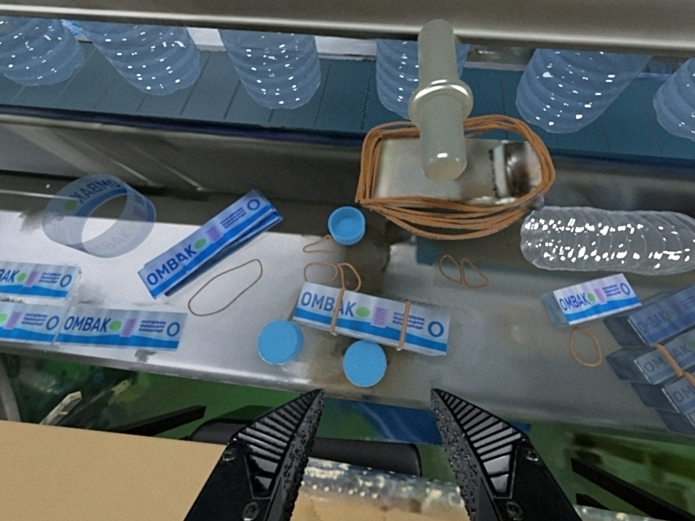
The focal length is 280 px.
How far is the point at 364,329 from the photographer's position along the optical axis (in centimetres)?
21.3

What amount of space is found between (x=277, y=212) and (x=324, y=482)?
0.282m

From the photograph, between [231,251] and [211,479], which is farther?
[231,251]

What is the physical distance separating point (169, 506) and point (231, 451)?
304 mm

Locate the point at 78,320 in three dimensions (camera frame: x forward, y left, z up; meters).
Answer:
(0.273, 0.227, -0.045)

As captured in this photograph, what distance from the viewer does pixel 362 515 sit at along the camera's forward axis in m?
0.312

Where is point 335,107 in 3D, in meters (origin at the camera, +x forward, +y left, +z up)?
(0.223, 0.008, 0.131)

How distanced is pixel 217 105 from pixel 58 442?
40.4 centimetres

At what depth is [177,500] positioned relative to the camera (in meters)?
0.335

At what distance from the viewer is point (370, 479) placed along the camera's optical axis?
12.58 inches

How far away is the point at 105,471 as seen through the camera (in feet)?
1.152

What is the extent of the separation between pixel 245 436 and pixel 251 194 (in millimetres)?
208

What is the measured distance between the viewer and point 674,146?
183mm

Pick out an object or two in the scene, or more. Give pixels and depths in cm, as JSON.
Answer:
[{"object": "label", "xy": [39, 278], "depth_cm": 28.9}, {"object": "blue strip", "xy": [118, 241], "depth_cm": 27.2}, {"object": "bottle", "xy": [624, 244], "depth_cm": 19.4}, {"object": "loose blue cap", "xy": [359, 366], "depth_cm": 22.2}, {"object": "banded strip pack", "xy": [354, 318], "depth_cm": 21.6}]

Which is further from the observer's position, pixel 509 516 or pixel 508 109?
pixel 508 109

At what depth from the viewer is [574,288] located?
0.698 feet

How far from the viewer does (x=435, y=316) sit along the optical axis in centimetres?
21.0

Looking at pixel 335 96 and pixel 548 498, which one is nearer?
pixel 548 498
